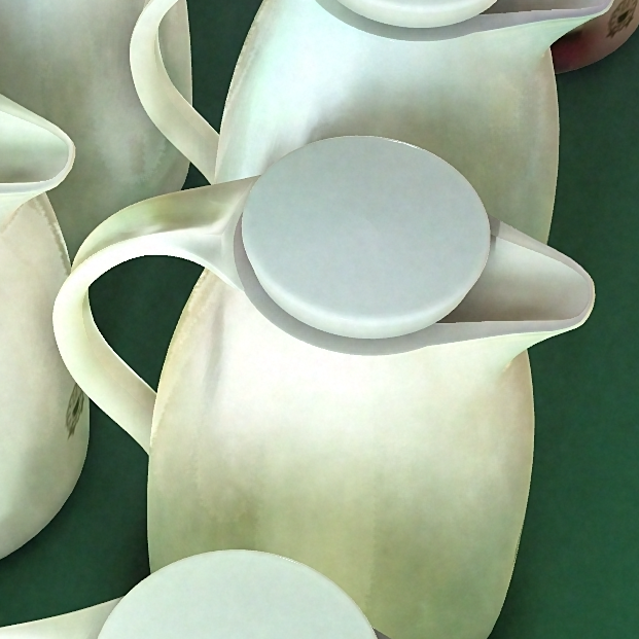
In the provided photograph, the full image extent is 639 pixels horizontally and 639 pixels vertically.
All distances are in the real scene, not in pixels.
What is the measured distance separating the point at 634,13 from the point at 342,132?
0.303 meters

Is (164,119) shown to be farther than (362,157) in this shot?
Yes

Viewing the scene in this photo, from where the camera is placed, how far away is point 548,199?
0.835 metres

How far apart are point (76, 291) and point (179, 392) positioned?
0.054 meters

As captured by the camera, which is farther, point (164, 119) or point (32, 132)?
point (164, 119)

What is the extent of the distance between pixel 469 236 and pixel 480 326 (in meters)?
0.031

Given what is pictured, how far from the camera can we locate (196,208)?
691mm

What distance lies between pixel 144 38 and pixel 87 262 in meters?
0.150

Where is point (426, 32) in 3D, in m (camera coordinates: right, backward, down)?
(0.040, -0.745, -0.108)

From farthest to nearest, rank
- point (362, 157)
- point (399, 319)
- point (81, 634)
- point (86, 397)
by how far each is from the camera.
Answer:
point (86, 397) > point (362, 157) > point (399, 319) > point (81, 634)

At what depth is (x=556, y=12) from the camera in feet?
2.467

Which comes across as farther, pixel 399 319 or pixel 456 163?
pixel 456 163

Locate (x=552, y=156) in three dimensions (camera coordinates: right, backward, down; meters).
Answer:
(0.096, -0.821, -0.067)

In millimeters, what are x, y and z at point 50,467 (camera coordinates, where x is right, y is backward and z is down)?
(-108, -800, 60)

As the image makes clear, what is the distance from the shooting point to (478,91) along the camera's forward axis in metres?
0.760

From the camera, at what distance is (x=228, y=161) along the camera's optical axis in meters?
0.827

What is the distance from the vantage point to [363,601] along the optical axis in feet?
2.347

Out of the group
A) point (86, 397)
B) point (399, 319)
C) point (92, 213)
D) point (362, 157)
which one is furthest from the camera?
point (92, 213)

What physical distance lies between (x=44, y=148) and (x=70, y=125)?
15.2 cm

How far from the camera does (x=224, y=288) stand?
2.208 ft

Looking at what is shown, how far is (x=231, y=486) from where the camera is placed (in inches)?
27.34

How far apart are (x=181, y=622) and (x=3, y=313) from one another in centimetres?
19.7

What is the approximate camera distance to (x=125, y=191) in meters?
0.896
